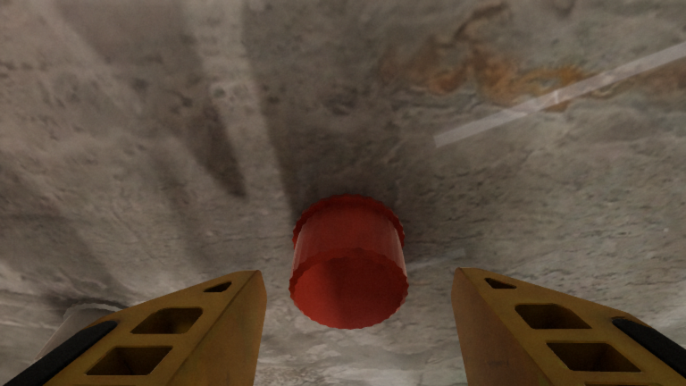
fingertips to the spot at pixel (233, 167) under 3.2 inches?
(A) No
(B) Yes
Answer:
(B) Yes
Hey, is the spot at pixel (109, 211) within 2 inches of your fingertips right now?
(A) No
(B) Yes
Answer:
(A) No
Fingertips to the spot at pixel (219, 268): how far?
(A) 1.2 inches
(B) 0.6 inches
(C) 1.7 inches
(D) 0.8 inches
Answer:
(C) 1.7 inches
